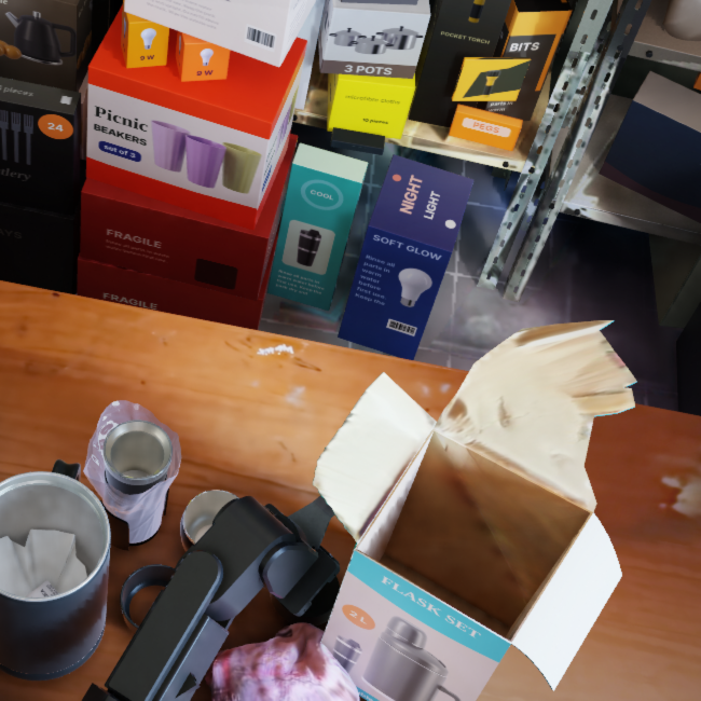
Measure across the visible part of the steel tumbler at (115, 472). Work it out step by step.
Real span ≈ 8.9 cm
Edges: (85, 463), (169, 488)
Span in pixels = sqrt((169 - 85)^2 + (488 - 463)^2) = 88 px
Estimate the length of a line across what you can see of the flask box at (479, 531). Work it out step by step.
Real span ≈ 30.0 cm
Edges: (471, 367), (487, 682)
Span in pixels = sqrt((487 - 471)^2 + (682 - 367)^2) = 315 px
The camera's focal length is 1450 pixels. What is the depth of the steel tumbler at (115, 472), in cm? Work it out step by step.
Distance from the camera = focal length * real span / span in pixels = 1450 * 8.9 / 88 = 146.6 cm
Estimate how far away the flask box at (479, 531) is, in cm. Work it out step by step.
Distance from the camera = focal length * real span / span in pixels = 1450 * 30.0 / 315 = 138.1 cm
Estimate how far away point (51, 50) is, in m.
2.649
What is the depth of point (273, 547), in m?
1.345
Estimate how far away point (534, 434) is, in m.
1.389
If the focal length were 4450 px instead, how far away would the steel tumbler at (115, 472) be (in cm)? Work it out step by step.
Distance from the camera = focal length * real span / span in pixels = 4450 * 8.9 / 88 = 450.1 cm
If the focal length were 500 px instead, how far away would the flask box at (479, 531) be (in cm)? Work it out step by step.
Distance from the camera = focal length * real span / span in pixels = 500 * 30.0 / 315 = 47.6 cm
